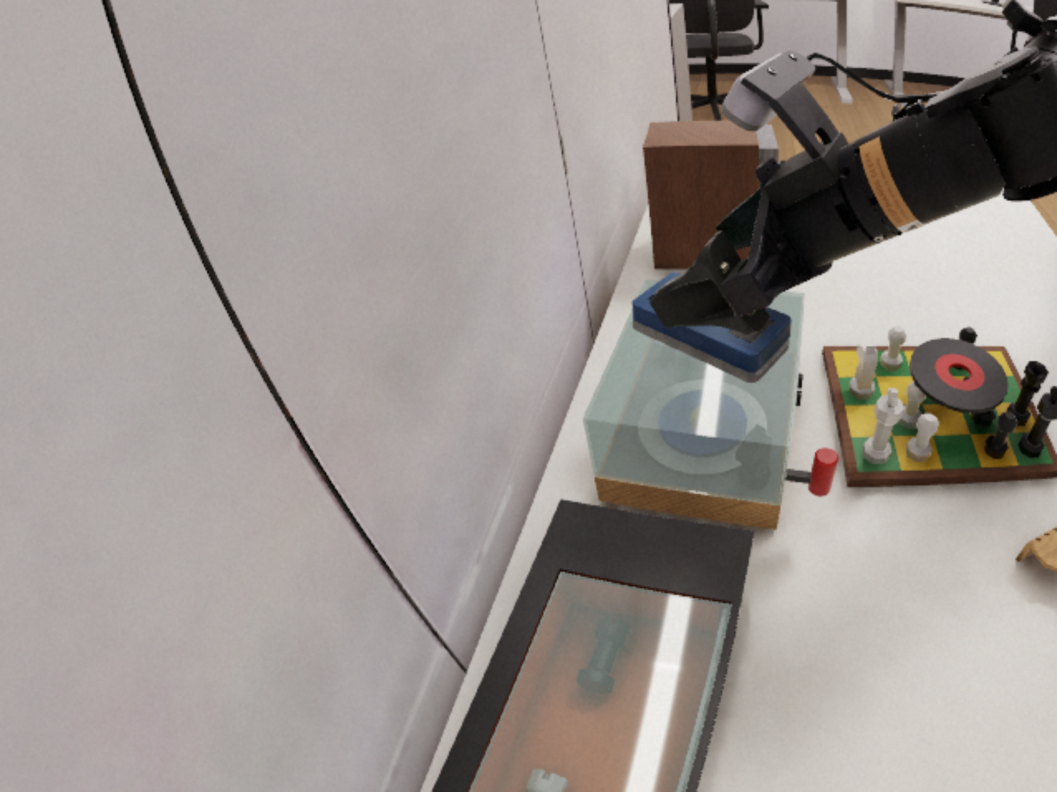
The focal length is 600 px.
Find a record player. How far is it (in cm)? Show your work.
Position in the image: (696, 426)
Endpoints: (585, 432), (795, 409)
Size in the image = √((795 − 585)² + (432 − 409)²) = 211 px
True size ≈ 14.0 cm
Depth = focal length × true size ÷ size in the image = 600 × 14.0 ÷ 211 = 39.8 cm
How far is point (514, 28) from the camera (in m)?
0.420
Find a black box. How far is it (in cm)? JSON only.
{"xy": [618, 587], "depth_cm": 34.5}
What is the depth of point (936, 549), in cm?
36.9
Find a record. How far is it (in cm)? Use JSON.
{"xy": [941, 355], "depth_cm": 44.1}
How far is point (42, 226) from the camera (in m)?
0.118
